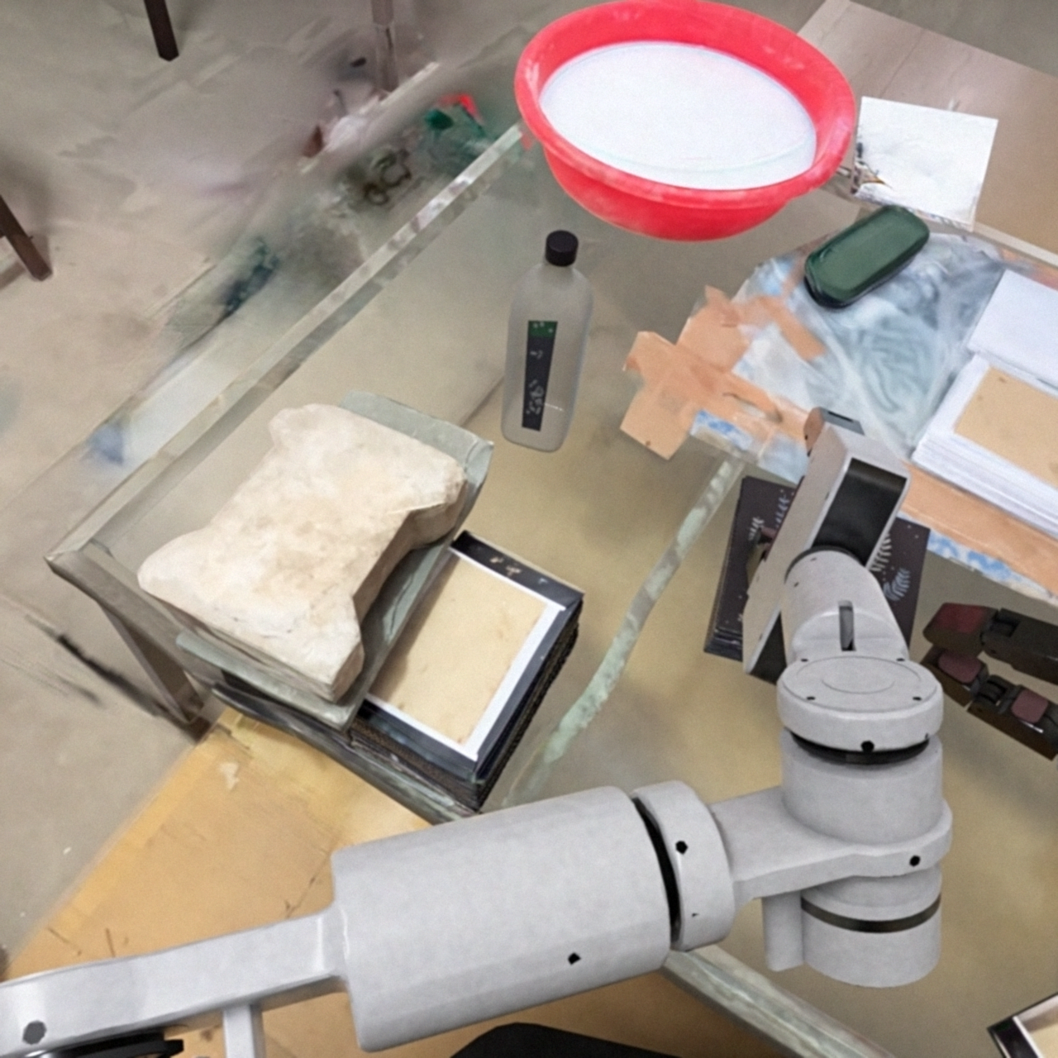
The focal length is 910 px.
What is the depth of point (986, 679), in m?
0.808
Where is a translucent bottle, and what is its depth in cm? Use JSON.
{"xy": [558, 295], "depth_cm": 78.3}
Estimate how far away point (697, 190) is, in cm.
101.8
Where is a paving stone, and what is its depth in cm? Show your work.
Pixel: (290, 545)
Opposite edges: (228, 654), (382, 425)
Span in the image = sqrt((382 - 228)^2 + (654 - 425)^2) = 276 px
Actual span: about 19.7 cm
Distance from the camera = focal length * actual span / span in the image = 910 * 19.7 / 276 = 65.0 cm
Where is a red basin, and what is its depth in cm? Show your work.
Pixel: (727, 125)
Opposite edges: (525, 121), (854, 121)
Span in the image = 854 - 525 = 329 px
Actual span: about 40.2 cm
Distance from the camera = focal length * actual span / span in the image = 910 * 40.2 / 329 = 111.2 cm
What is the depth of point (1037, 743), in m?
0.767
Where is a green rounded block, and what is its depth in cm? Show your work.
Pixel: (846, 272)
Opposite edges: (846, 228), (884, 284)
Span in the image = sqrt((884 - 846)^2 + (284 - 228)^2) = 68 px
Actual span: about 8.5 cm
Distance from the camera = focal length * actual span / span in the image = 910 * 8.5 / 68 = 113.8 cm
